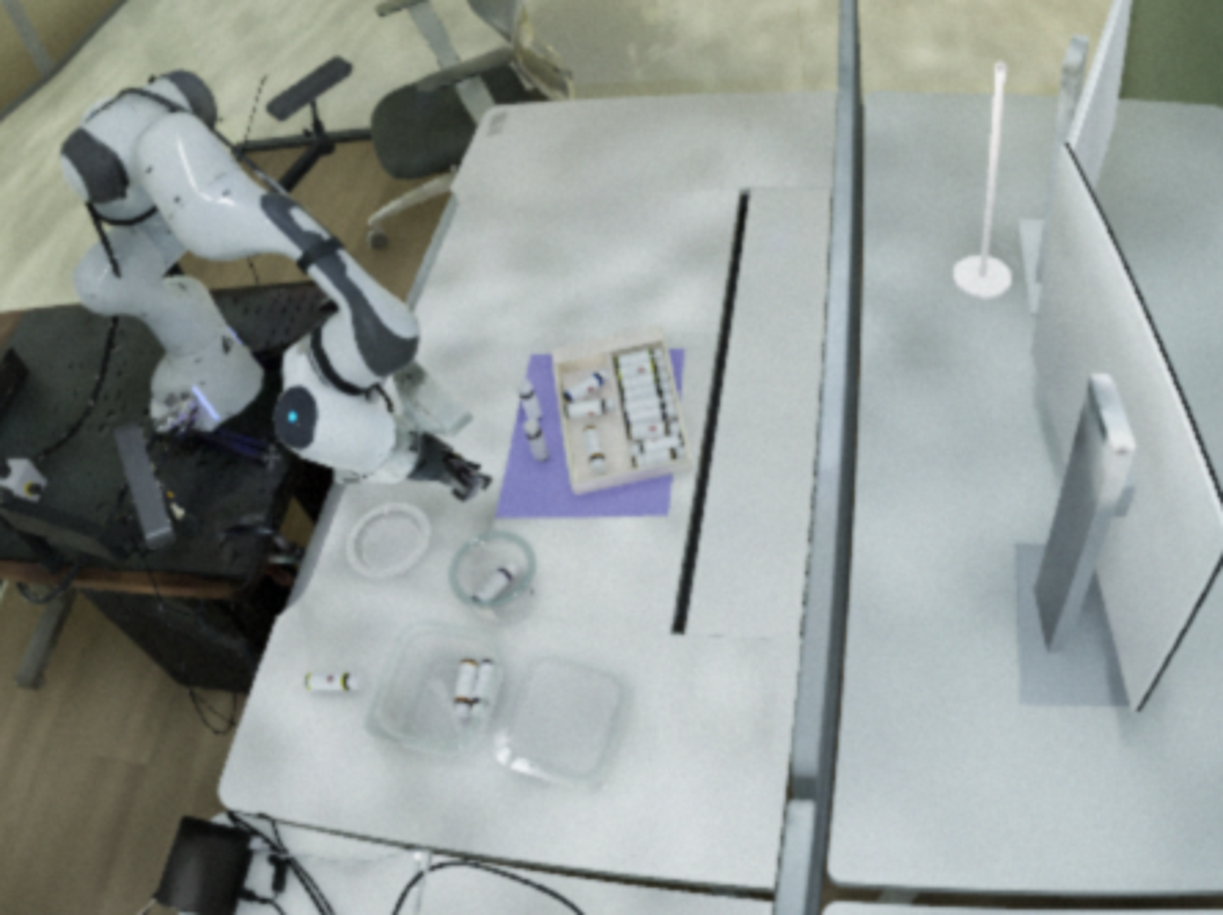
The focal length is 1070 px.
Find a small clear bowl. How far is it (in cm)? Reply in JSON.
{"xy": [490, 553], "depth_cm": 149.1}
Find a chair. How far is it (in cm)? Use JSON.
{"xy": [430, 111], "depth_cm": 287.4}
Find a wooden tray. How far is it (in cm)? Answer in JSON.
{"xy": [584, 361], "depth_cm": 171.0}
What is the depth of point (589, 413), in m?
1.645
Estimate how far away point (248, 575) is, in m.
1.548
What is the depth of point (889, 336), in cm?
166.1
